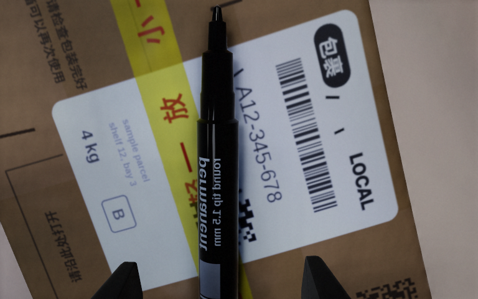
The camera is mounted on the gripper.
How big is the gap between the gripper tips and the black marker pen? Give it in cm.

4.8

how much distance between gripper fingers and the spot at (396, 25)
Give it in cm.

19.7

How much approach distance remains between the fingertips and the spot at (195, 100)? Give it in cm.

6.6

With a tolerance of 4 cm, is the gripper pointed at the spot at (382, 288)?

no

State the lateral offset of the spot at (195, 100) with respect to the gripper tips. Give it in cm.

1.1 to the left

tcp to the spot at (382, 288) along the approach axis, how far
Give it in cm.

3.9

